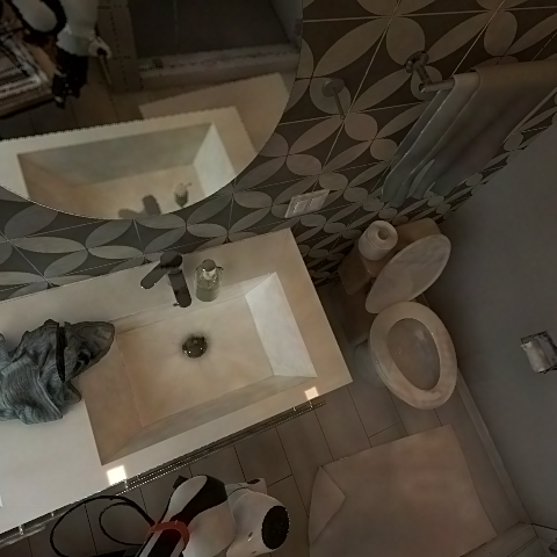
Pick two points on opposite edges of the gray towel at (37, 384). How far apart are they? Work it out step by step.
True span ~ 21.5 cm
Opposite edges: (36, 423), (41, 326)
Span in the image = sqrt((41 - 36)**2 + (423 - 326)**2) = 97 px
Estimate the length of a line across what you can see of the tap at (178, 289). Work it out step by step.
True span ~ 8.8 cm
Opposite edges: (174, 274), (183, 307)
Span in the image = sqrt((183 - 174)**2 + (307 - 274)**2) = 34 px
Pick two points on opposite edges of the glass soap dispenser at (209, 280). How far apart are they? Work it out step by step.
True span ~ 6.8 cm
Opposite edges: (194, 278), (221, 282)
Span in the image = sqrt((221 - 194)**2 + (282 - 278)**2) = 27 px
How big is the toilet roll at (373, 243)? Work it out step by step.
True span ~ 15.1 cm
Opposite edges: (362, 255), (392, 225)
Span in the image = sqrt((392 - 362)**2 + (255 - 225)**2) = 42 px
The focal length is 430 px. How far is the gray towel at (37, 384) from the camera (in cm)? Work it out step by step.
Distance from the camera = focal length * true span / span in the image = 430 * 21.5 / 97 = 95.3 cm
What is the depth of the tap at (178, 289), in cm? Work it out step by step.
Distance from the camera = focal length * true span / span in the image = 430 * 8.8 / 34 = 111.3 cm
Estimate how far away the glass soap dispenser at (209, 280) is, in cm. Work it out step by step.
Distance from the camera = focal length * true span / span in the image = 430 * 6.8 / 27 = 108.3 cm
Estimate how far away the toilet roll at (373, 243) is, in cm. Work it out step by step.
Distance from the camera = focal length * true span / span in the image = 430 * 15.1 / 42 = 154.6 cm
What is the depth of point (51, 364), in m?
0.938
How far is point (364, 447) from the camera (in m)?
2.043
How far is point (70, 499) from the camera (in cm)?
94.8
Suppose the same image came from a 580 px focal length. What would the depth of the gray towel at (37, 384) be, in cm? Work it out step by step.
Distance from the camera = focal length * true span / span in the image = 580 * 21.5 / 97 = 128.6 cm
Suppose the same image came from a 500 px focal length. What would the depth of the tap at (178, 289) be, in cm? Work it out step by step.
Distance from the camera = focal length * true span / span in the image = 500 * 8.8 / 34 = 129.4 cm
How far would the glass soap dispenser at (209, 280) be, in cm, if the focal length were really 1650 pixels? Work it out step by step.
Distance from the camera = focal length * true span / span in the image = 1650 * 6.8 / 27 = 415.6 cm
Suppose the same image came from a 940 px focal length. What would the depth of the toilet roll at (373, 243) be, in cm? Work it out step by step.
Distance from the camera = focal length * true span / span in the image = 940 * 15.1 / 42 = 338.0 cm
